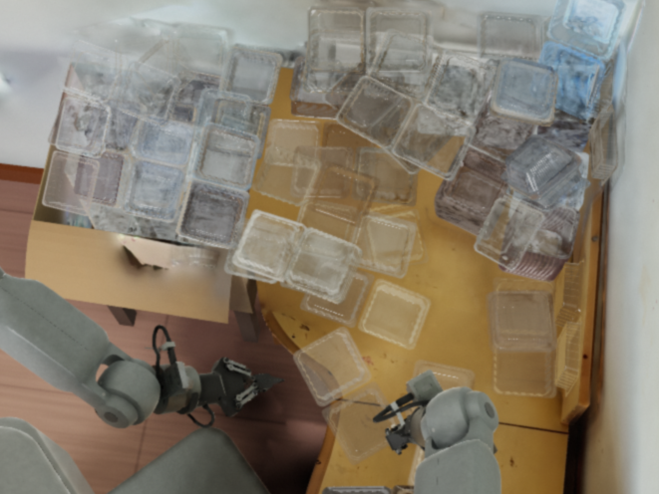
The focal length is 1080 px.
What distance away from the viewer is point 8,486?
0.850 metres

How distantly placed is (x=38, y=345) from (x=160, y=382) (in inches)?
7.67

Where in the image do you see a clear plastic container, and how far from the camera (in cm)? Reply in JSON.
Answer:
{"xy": [324, 378], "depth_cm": 182.1}

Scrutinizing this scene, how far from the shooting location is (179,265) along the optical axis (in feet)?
6.434

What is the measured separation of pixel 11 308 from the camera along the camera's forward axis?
4.959ft

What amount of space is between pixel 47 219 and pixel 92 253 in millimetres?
159

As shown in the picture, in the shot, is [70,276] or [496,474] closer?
[496,474]

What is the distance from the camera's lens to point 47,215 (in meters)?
2.072

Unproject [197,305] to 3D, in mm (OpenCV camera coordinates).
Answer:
(-241, 107, 1968)

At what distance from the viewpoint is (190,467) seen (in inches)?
89.16

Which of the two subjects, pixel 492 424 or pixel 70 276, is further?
pixel 70 276

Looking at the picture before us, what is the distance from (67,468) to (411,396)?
51.6cm

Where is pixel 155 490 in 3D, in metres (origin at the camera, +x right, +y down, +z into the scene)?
(-0.364, 0.509, 2.249)

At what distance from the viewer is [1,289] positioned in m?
1.517

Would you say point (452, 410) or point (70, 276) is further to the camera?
point (70, 276)

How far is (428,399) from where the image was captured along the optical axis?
1.532 metres

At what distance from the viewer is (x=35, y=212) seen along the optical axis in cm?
200.4

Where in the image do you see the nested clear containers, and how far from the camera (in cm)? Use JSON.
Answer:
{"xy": [299, 244], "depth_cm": 185.1}

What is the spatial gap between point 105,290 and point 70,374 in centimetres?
46.9
